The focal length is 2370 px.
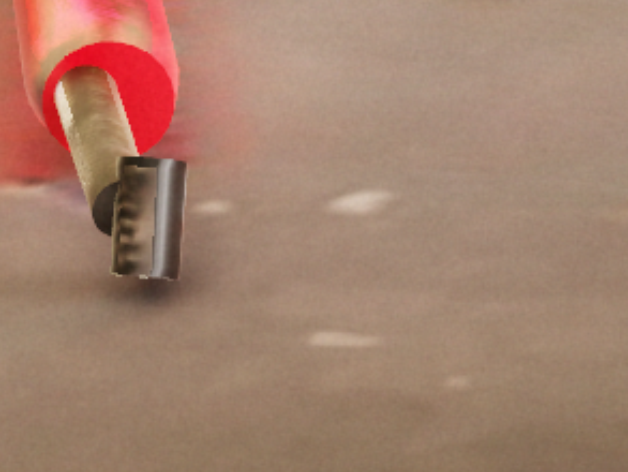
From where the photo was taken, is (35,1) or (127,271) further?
(35,1)

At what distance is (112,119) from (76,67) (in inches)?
1.03

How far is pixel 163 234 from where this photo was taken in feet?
1.208

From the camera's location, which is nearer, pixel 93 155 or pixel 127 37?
pixel 93 155

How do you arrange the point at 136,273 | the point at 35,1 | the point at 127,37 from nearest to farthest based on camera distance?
the point at 136,273 → the point at 127,37 → the point at 35,1

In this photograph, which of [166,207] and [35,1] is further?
[35,1]

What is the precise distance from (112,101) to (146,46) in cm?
2.1

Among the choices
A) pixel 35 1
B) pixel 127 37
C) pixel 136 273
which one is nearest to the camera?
pixel 136 273

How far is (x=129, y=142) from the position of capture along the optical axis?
0.388m

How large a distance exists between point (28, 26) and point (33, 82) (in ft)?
0.064

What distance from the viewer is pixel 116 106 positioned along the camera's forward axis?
40.3 centimetres

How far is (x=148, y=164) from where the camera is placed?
36.8 centimetres

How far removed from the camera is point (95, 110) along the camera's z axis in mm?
397

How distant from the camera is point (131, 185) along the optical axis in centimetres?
36.8

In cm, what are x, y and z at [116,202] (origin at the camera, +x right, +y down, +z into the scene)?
(-3.1, -0.5, 37.1)

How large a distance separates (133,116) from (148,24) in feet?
0.059

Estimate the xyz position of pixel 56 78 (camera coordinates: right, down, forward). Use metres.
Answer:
(-0.045, -0.028, 0.418)

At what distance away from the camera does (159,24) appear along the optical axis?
1.429 feet

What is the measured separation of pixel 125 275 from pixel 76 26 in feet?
0.213

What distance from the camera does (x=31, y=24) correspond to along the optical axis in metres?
0.439

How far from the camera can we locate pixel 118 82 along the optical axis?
42.0 cm

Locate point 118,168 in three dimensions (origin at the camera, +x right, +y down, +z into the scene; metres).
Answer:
(-0.031, -0.011, 0.371)
